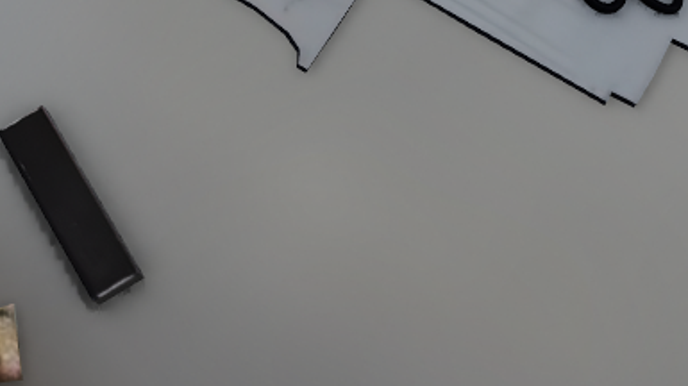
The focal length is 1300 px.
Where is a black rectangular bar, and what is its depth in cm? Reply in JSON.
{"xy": [59, 193], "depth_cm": 99.0}
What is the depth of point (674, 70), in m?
1.009
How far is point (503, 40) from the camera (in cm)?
101.7
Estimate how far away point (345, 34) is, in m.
1.031
